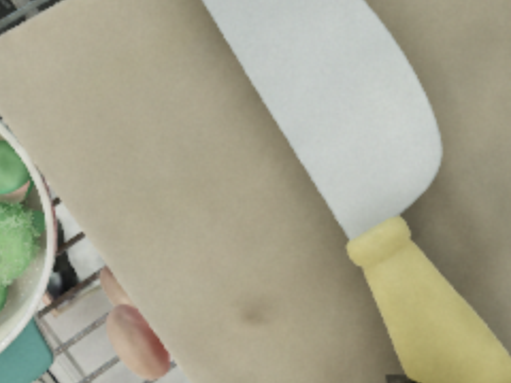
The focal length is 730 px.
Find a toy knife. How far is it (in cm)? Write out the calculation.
Location: (254, 1)
Edges: (317, 186), (436, 120)
Size in the image = √((436 - 317)² + (186 - 120)²) = 136 px
True size ≈ 2.7 cm
Depth = focal length · true size / size in the image = 730 · 2.7 / 136 = 14.5 cm
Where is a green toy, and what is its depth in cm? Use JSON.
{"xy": [9, 235], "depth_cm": 32.3}
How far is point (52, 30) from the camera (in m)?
0.143
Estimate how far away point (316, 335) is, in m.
0.165
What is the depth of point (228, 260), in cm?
15.8
